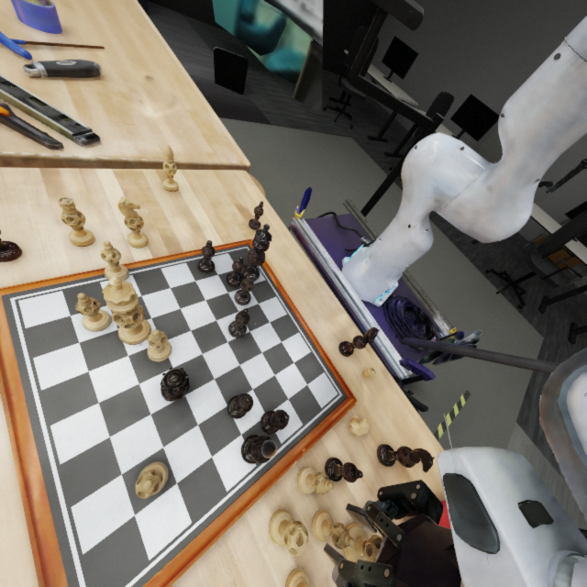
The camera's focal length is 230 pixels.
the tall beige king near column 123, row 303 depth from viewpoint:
0.230 m
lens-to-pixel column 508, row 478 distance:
0.135 m
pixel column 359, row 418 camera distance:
0.386 m
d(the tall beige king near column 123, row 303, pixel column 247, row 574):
0.319 m
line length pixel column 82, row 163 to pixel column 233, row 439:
0.584 m
